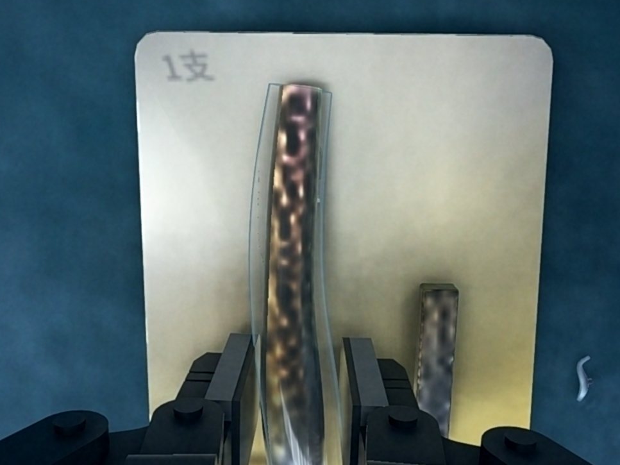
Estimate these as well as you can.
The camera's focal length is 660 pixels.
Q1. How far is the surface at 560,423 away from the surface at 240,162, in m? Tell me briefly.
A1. I get 0.124 m.

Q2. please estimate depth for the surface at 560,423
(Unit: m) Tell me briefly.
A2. 0.195 m, roughly.

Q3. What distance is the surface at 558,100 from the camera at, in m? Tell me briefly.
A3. Its depth is about 0.176 m.

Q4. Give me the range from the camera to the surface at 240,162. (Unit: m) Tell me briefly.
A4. The depth is 0.147 m.

